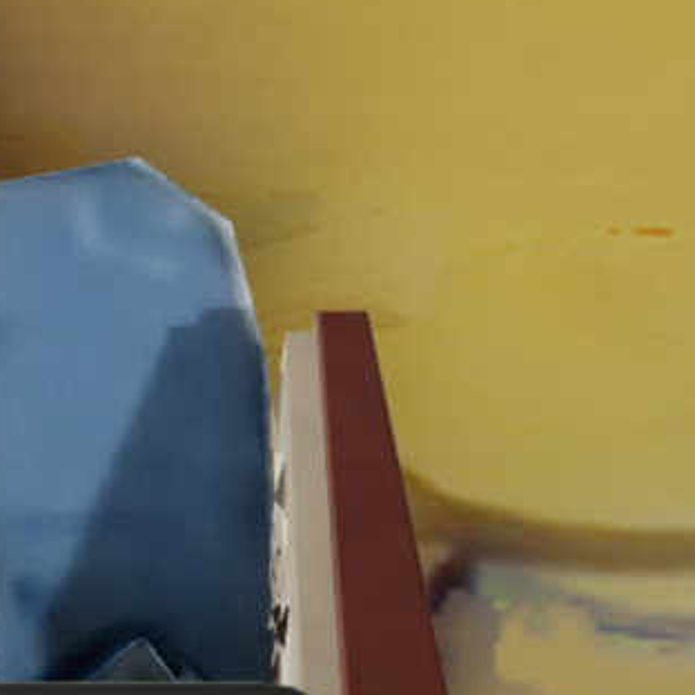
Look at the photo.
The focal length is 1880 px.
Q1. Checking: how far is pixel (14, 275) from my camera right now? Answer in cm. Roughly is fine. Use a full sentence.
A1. The z-distance from the camera to pixel (14, 275) is 14 centimetres.

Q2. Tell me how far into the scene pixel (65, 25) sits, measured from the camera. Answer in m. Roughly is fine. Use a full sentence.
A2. Measured from the camera, pixel (65, 25) is 0.20 metres away.

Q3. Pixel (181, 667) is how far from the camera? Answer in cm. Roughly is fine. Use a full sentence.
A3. The distance between the lens and pixel (181, 667) is 13 centimetres.

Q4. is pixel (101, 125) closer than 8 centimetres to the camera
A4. Nope

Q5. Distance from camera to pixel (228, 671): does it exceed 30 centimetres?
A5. Nope

